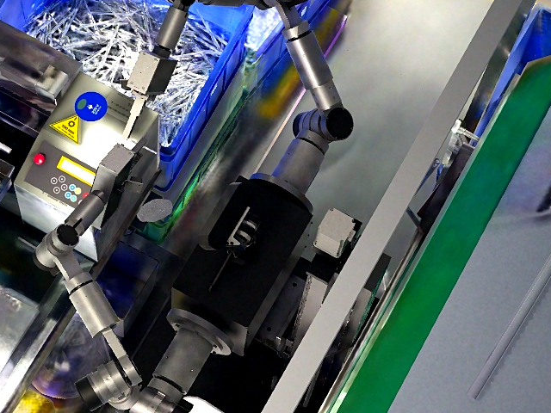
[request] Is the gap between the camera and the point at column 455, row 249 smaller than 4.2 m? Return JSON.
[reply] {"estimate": true}
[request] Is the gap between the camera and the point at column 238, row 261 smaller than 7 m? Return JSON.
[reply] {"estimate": true}
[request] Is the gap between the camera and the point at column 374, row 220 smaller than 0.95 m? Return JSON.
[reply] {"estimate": false}
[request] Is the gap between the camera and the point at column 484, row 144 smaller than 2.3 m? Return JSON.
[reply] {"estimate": false}
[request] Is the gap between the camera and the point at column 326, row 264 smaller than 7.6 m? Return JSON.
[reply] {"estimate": true}
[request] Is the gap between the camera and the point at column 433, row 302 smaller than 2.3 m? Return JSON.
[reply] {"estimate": false}
